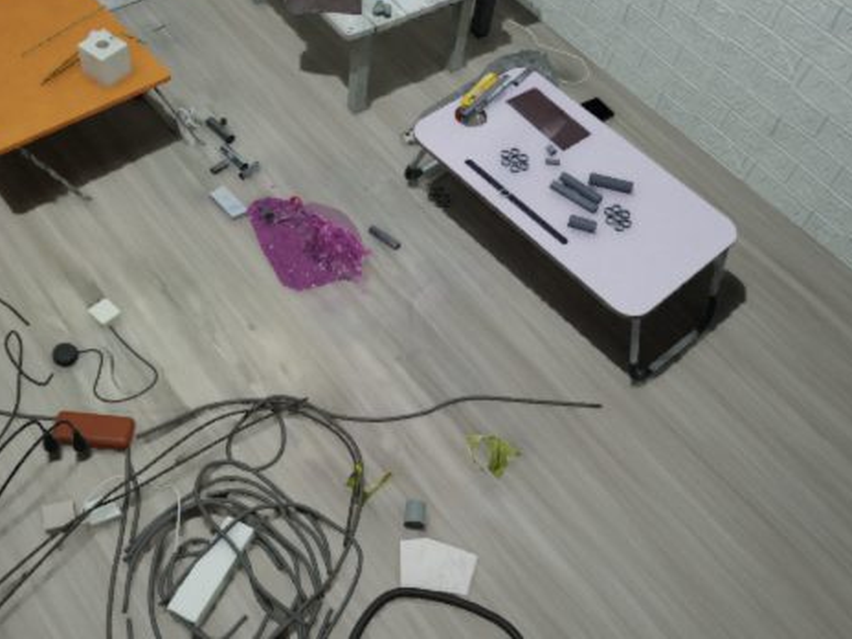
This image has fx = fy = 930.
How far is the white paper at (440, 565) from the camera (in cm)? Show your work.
Physical size ≈ 14.9 cm
Edge pixels: (400, 560), (473, 570)
Apparent size = √((473 - 400)² + (570 - 560)²) = 74 px
Distance = focal length × physical size / apparent size = 930 × 14.9 / 74 = 187.3 cm
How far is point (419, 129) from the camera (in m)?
2.227
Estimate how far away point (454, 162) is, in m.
2.175
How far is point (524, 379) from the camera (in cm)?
217.2
